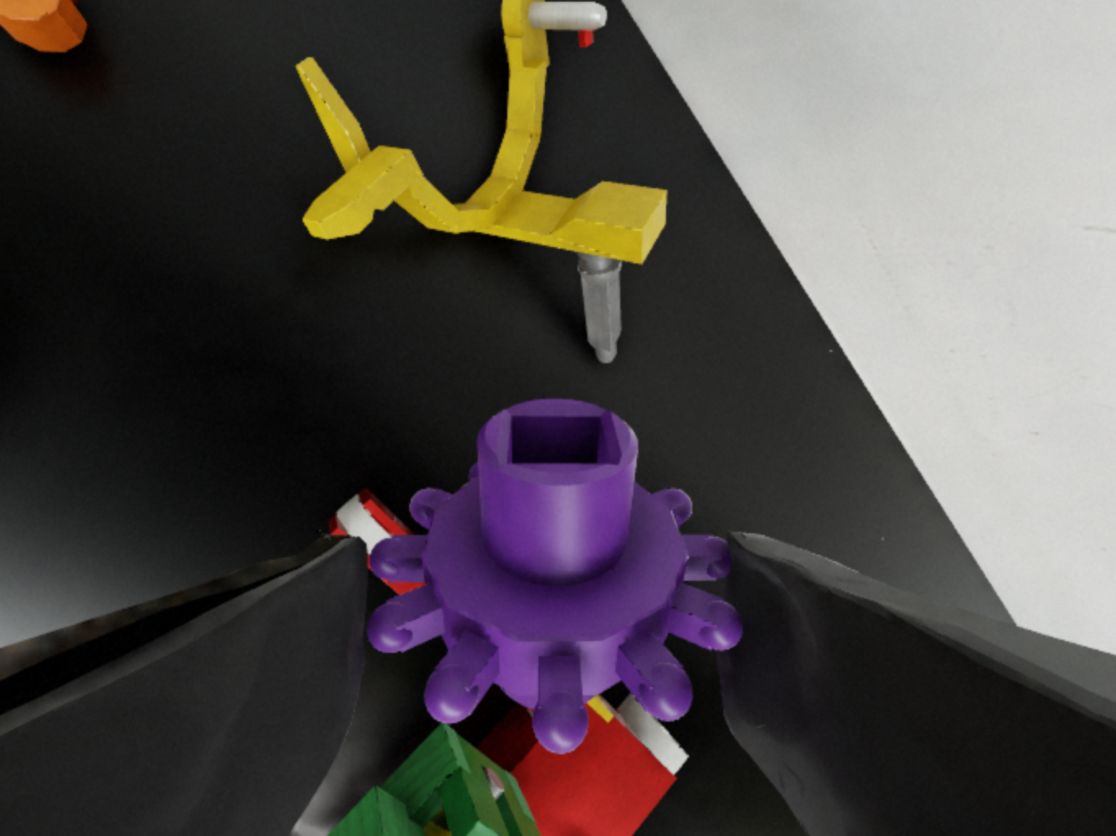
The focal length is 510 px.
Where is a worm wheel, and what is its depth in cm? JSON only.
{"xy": [596, 609], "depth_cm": 5.9}
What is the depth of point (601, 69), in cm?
22.6
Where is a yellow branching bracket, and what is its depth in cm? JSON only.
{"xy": [506, 210], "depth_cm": 19.9}
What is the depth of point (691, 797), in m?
0.329
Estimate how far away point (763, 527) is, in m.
0.319
